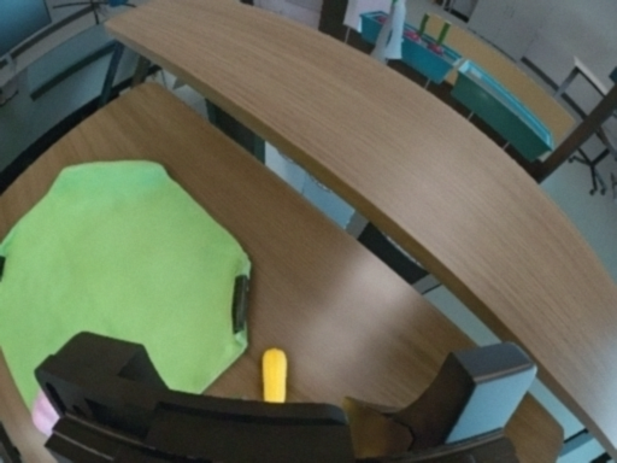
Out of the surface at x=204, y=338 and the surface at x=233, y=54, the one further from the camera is the surface at x=204, y=338.
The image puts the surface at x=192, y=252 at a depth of 0.234 metres.
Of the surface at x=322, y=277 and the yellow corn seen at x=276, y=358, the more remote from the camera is the surface at x=322, y=277.
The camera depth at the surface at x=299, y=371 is 0.204 metres.
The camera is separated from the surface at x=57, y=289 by 0.193 metres.
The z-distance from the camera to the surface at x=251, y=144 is 0.878 metres.
